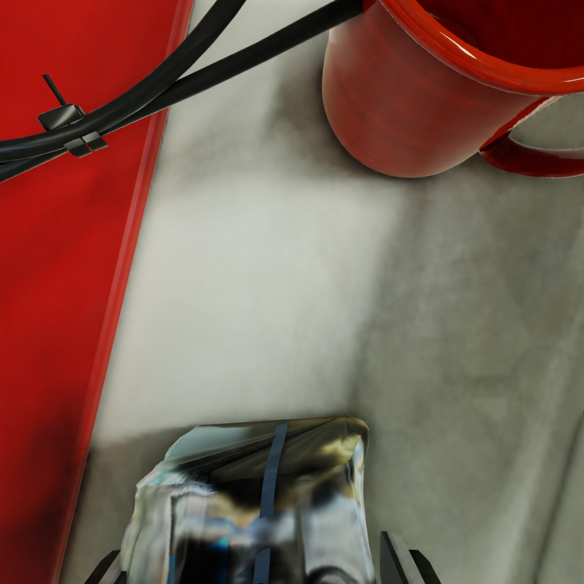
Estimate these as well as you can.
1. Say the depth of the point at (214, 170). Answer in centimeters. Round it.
15 cm
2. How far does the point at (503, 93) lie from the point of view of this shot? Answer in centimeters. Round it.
8 cm
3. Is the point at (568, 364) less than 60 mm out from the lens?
no
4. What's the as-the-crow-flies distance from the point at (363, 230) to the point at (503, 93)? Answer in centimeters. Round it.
8 cm
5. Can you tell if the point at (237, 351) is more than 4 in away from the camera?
yes
